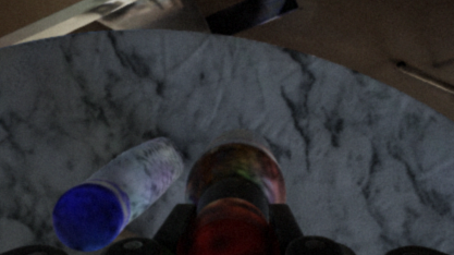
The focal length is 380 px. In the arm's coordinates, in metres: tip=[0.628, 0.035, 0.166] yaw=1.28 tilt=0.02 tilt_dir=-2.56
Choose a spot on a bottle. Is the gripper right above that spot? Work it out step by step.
Bottle: pixel (132, 171)
Going straight down, the gripper lands at: (240, 161)
Offset right in the picture ≈ -0.065 m
Offset up in the picture ≈ 0.000 m
Picture right, in the arm's axes = (cos(yaw), sin(yaw)) = (cos(1.28), sin(1.28)) = (0.287, 0.958)
Picture up, in the arm's axes = (-sin(yaw), cos(yaw)) = (-0.958, 0.287)
Move = offset right × picture right + offset up × picture up = -0.065 × (0.287, 0.958) + 0.000 × (-0.958, 0.287) = (-0.019, -0.062) m
New position = tip + move = (0.628, 0.035) + (-0.019, -0.062) = (0.609, -0.027) m
Distance to move = √((-0.019)² + (-0.062)²) = 0.065 m
Lined up (within 0.02 m)? 0.065 ≥ 0.02, so no
